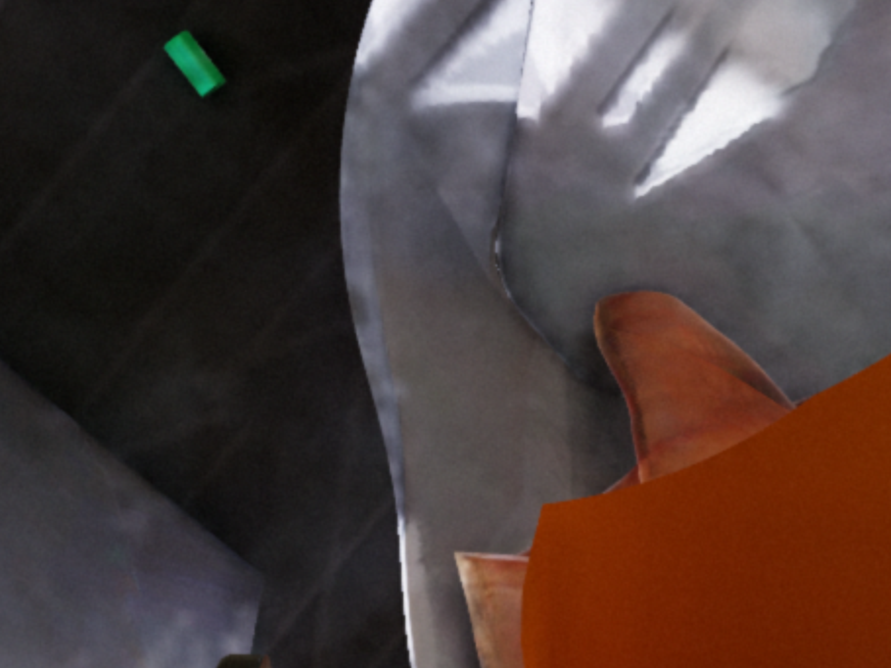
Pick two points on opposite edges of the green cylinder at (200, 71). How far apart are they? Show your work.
Physical size: about 6.2 cm
Edges: (174, 37), (215, 90)
Apparent size = sqrt((215 - 174)^2 + (90 - 37)^2) = 67 px
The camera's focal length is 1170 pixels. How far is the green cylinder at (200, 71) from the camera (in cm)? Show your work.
Distance from the camera = focal length * physical size / apparent size = 1170 * 6.2 / 67 = 108.3 cm
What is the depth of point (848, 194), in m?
0.93
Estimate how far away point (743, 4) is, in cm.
86.3
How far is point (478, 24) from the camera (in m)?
0.83
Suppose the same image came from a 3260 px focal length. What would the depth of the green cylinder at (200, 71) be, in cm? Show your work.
Distance from the camera = focal length * physical size / apparent size = 3260 * 6.2 / 67 = 301.7 cm
